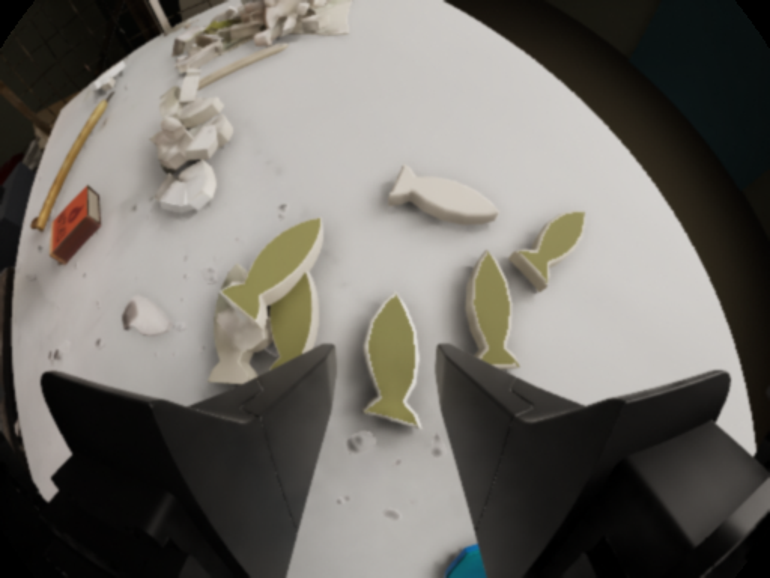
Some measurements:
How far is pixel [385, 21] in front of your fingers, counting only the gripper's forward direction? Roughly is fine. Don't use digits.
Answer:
eight inches
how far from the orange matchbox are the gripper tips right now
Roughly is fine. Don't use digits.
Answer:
ten inches
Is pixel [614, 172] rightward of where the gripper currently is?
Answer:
yes
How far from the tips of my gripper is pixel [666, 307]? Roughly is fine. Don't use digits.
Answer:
seven inches
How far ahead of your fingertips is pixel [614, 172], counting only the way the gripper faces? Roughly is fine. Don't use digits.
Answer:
four inches
